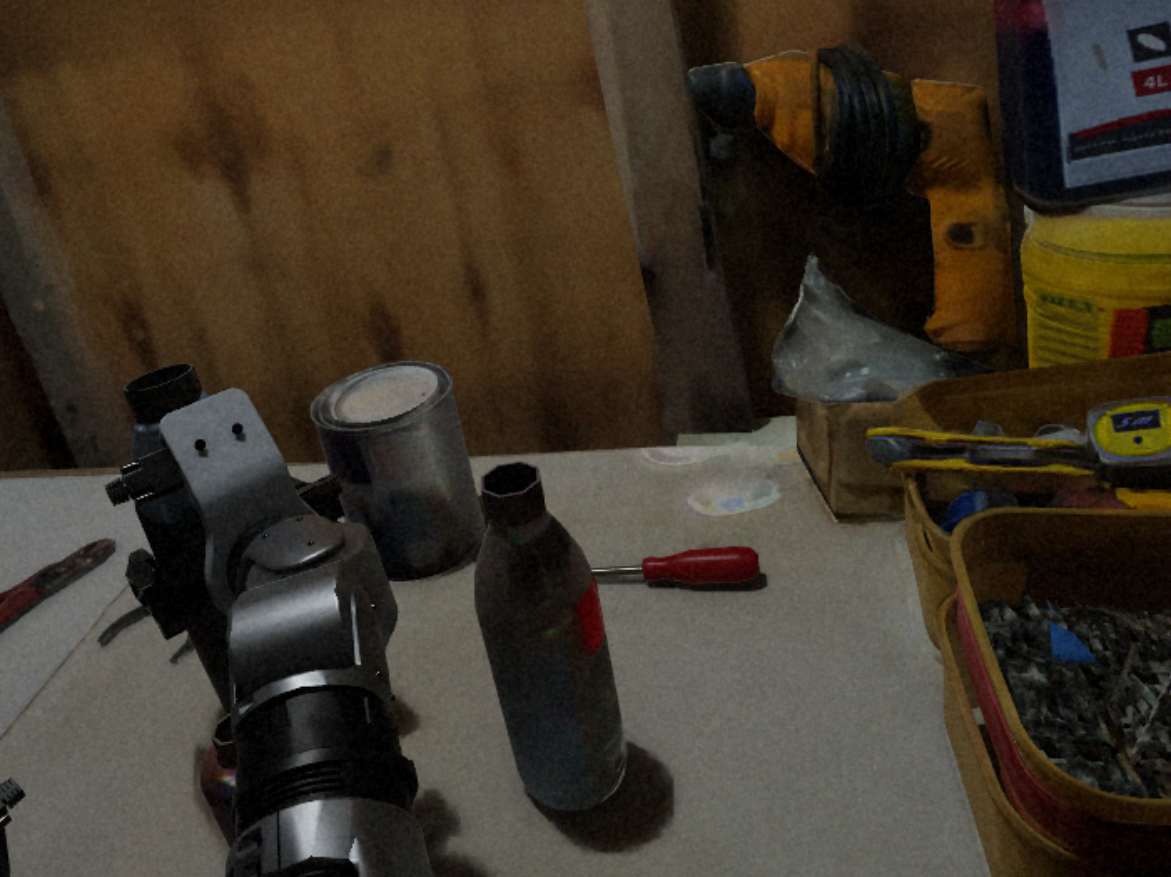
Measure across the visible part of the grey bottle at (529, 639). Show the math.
Actual span ≈ 6.0 cm
Edges: (486, 650), (602, 621)
Span in pixels = √((602 − 486)² + (650 − 621)²) = 120 px
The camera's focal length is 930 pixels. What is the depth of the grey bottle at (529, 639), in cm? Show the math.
Depth = focal length × actual span ÷ span in pixels = 930 × 6.0 ÷ 120 = 46.5 cm
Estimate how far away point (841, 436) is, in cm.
64.6
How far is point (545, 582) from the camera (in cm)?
44.2
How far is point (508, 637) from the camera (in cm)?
45.0
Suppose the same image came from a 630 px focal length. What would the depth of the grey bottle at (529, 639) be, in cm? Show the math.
Depth = focal length × actual span ÷ span in pixels = 630 × 6.0 ÷ 120 = 31.5 cm
